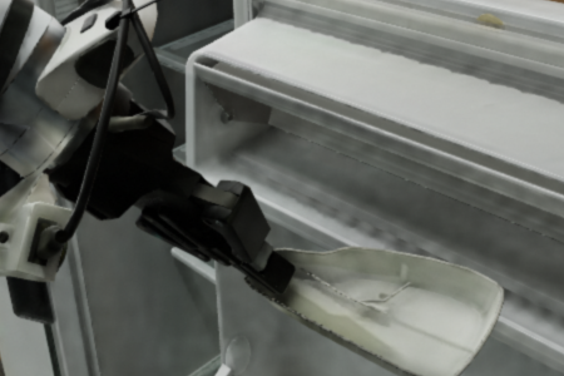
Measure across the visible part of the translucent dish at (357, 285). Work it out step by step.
Real span ≈ 12.6 cm
Opposite edges: (298, 249), (482, 347)
Span in pixels = √((482 − 298)² + (347 − 249)²) = 208 px
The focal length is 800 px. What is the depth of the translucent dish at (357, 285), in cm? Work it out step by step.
Distance from the camera = focal length × real span ÷ span in pixels = 800 × 12.6 ÷ 208 = 48.5 cm
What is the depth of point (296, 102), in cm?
57.9
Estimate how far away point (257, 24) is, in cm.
70.1
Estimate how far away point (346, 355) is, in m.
0.810
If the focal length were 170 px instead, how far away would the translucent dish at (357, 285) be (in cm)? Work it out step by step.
Distance from the camera = focal length × real span ÷ span in pixels = 170 × 12.6 ÷ 208 = 10.3 cm
